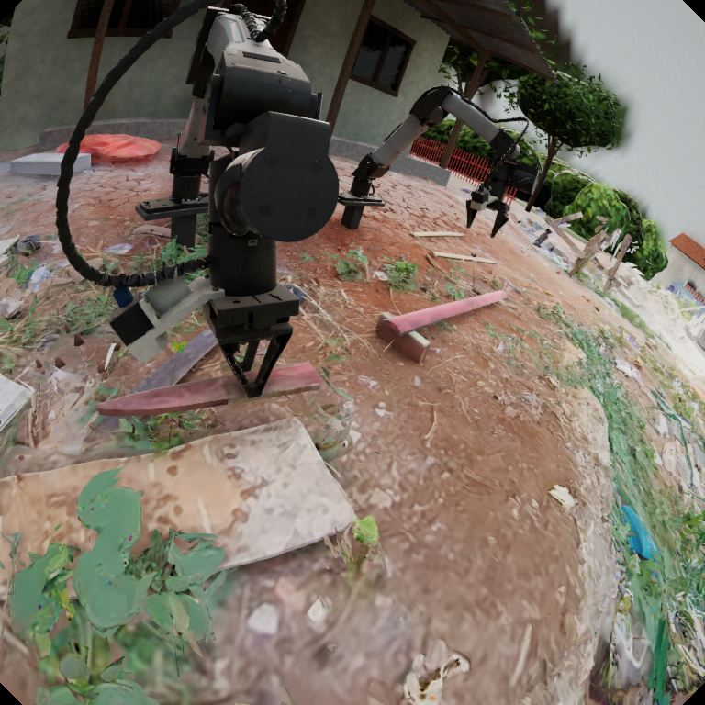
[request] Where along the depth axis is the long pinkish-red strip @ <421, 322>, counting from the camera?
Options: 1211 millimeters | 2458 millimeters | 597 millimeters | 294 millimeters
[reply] 597 millimeters
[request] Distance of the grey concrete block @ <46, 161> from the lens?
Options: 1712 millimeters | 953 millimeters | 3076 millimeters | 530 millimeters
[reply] 953 millimeters
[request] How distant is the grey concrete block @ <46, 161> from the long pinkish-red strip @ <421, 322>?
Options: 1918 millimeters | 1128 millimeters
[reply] 1918 millimeters
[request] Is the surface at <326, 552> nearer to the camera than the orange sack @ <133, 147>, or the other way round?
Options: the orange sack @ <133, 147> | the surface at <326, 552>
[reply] the surface at <326, 552>
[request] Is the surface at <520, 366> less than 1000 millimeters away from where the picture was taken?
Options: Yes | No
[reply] Yes
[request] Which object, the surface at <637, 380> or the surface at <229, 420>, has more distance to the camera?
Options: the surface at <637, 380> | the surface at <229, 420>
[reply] the surface at <637, 380>
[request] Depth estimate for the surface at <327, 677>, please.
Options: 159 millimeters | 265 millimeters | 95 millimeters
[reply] 159 millimeters
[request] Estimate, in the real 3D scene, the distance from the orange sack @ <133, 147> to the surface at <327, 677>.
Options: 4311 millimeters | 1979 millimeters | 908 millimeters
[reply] 1979 millimeters
